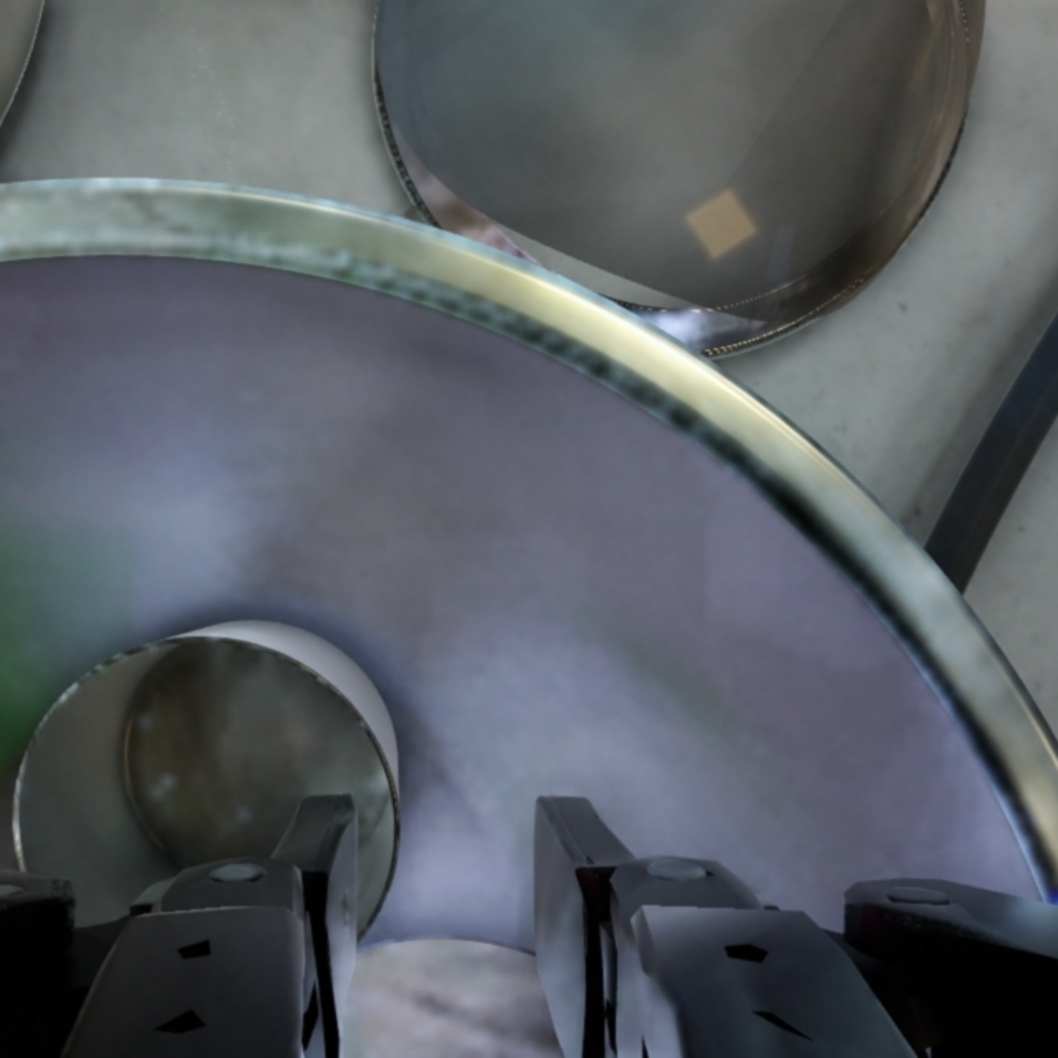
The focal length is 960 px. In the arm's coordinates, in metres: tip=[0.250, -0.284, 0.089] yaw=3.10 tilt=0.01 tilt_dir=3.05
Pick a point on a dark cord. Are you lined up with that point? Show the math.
Dark cord: at (956, 543)
Where the gripper would land: (439, 803)
Error right in the picture ≈ 0.082 m
Error up in the picture ≈ 0.043 m
Picture right, in the arm's axes = (cos(yaw), sin(yaw)) = (cos(3.10), sin(3.10)) = (-0.999, 0.042)
Picture up, in the arm's axes = (-sin(yaw), cos(yaw)) = (-0.042, -0.999)
Move = error right × picture right + error up × picture up = 0.082 × (-0.999, 0.042) + 0.043 × (-0.042, -0.999) = (-0.084, -0.040) m
New position = tip + move = (0.250, -0.284) + (-0.084, -0.040) = (0.166, -0.324) m
Distance to move = √((-0.084)² + (-0.040)²) = 0.093 m
Lined up (within 0.02 m)? 0.093 ≥ 0.02, so no
